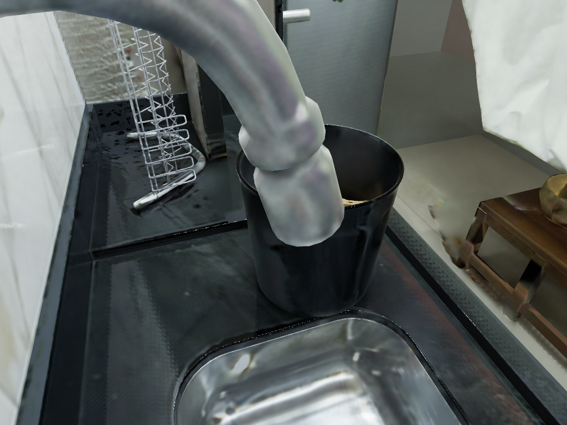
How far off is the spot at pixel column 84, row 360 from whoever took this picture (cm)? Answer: 50.3 cm
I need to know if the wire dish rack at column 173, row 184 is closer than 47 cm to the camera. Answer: no
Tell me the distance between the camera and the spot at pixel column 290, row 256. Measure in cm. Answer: 47.5 cm
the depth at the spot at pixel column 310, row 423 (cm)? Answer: 59.0 cm
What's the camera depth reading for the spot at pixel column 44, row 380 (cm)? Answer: 38.1 cm
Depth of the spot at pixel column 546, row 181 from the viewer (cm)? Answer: 151.9 cm
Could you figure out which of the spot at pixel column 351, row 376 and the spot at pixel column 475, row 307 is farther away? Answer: the spot at pixel column 351, row 376
